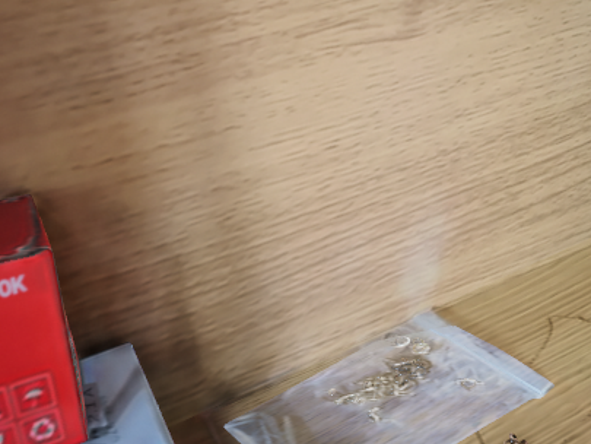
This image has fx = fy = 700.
I need the actual distance from the point at (29, 317) to the point at (420, 360), not the on-screen one. In m, please. Use a full sentence.
Answer:
The point at (29, 317) and the point at (420, 360) sit about 0.192 meters from each other.
I need the actual distance from the point at (78, 424) to the point at (26, 262), not the on-screen one. In m, please. Use a full sentence.
Answer:
The point at (78, 424) and the point at (26, 262) sit about 0.066 meters from each other.
I need the actual distance from the point at (26, 215) to the point at (18, 433), not the on-screen one. In m, please. Use a full sentence.
Answer:
The point at (26, 215) and the point at (18, 433) sit about 0.076 meters from each other.
Report the depth value at the point at (26, 215). In m, please. Use a full sentence.
Answer:
From where the picture was taken, the point at (26, 215) is about 0.264 meters away.
depth from camera for the point at (29, 317)
In m, please. Use a full sentence.
Answer:
The camera is separated from the point at (29, 317) by 0.237 meters.
depth from camera for the point at (18, 433)
In m, please. Use a full sentence.
Answer:
The point at (18, 433) appears at a camera distance of 0.249 meters.
